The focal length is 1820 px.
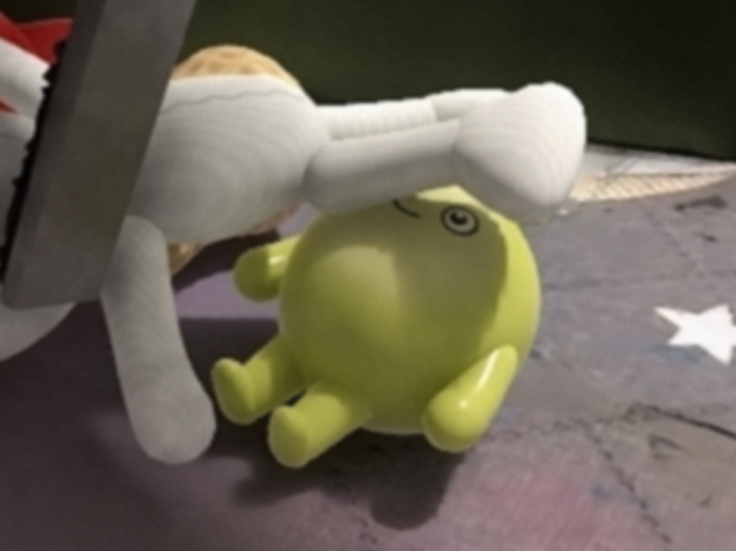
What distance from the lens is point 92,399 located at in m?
0.358

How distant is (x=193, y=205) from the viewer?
0.336m

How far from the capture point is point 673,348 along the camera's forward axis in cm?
40.8

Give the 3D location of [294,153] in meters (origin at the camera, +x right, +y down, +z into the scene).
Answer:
(-0.014, -0.023, 0.339)

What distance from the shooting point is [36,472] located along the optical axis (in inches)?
13.22

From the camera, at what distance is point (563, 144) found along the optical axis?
0.322m

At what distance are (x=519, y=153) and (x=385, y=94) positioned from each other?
0.549 ft

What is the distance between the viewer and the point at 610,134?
0.491 metres

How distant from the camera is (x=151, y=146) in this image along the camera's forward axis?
1.101 ft

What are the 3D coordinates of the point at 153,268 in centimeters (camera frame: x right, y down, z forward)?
(-3.9, -0.1, 33.4)

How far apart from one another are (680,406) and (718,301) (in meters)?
0.050

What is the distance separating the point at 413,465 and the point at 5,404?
0.079 m

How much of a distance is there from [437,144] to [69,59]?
0.069 meters

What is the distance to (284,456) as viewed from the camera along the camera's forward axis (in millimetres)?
336

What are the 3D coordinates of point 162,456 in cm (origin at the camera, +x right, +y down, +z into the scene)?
(-3.6, 3.1, 32.0)

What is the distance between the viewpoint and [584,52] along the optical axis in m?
0.478
